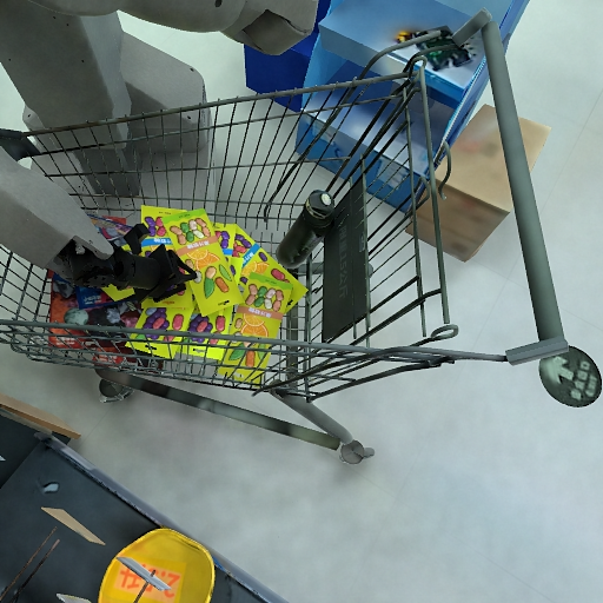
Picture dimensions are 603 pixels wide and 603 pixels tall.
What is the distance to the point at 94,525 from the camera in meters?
1.07

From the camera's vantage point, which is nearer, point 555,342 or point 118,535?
point 555,342

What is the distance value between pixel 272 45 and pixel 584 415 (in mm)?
1352

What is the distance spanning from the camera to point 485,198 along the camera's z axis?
52.46 inches

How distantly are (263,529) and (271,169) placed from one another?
3.822ft

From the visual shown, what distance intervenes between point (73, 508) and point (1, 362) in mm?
547

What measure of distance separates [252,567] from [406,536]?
0.41m

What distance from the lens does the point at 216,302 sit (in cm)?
96.5

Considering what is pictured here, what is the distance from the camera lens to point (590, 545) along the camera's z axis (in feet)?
4.20

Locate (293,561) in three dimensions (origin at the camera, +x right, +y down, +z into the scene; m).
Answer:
(-0.020, 0.664, 1.225)

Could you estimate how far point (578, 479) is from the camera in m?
1.35

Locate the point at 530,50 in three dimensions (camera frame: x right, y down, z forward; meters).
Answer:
(0.977, -1.072, 2.043)

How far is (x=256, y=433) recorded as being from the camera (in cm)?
134.5

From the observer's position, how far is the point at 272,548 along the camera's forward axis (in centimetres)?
123.4

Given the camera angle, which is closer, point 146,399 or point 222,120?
point 146,399

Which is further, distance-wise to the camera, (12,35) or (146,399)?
(146,399)

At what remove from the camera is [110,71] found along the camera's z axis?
1015mm

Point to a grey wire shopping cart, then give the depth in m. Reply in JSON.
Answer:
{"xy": [339, 299], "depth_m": 0.854}

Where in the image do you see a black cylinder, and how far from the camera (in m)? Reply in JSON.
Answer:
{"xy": [293, 258], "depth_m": 1.030}
